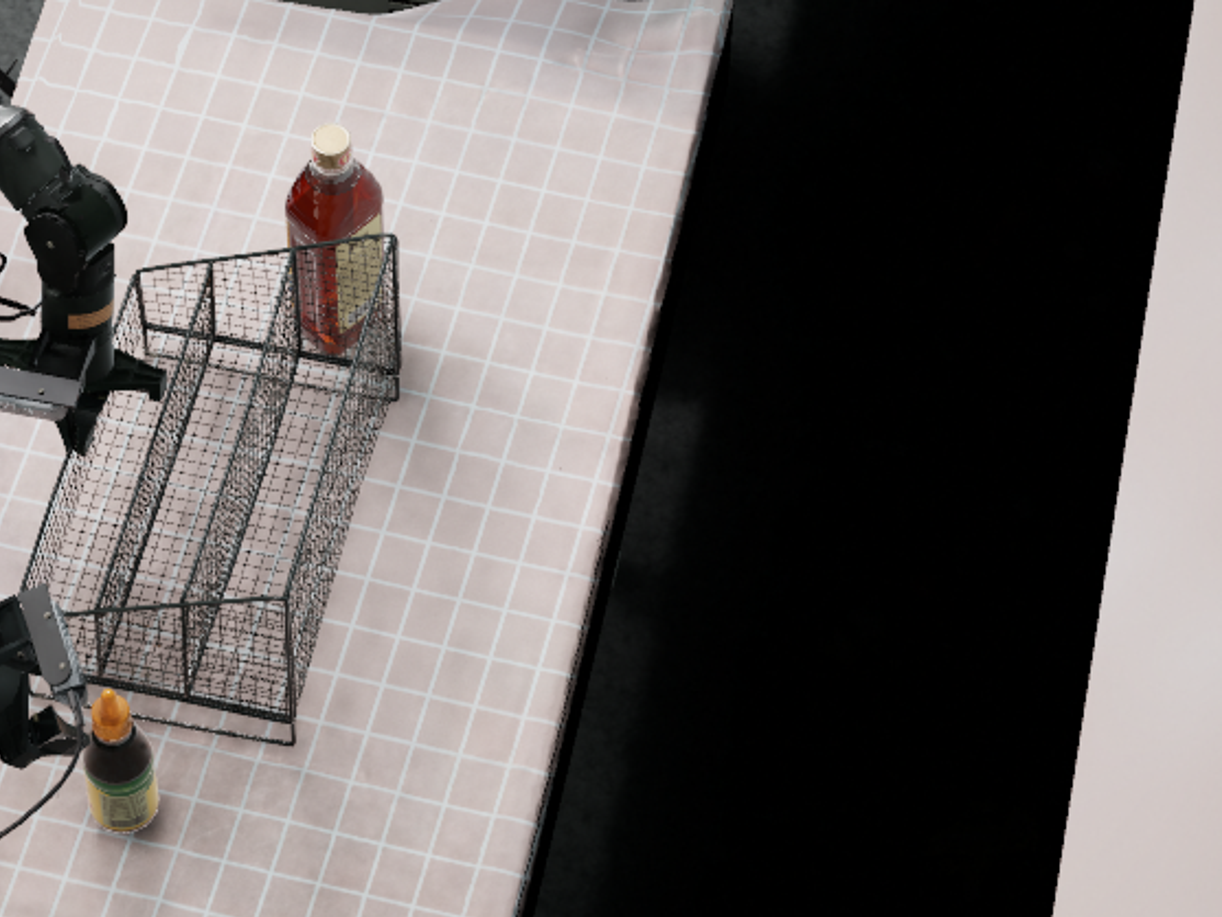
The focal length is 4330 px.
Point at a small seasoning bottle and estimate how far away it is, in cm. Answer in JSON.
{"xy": [121, 808], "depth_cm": 342.7}
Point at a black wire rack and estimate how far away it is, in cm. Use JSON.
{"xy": [185, 626], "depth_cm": 338.9}
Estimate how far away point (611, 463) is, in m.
3.662
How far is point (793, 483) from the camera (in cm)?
454.4
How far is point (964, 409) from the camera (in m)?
4.595
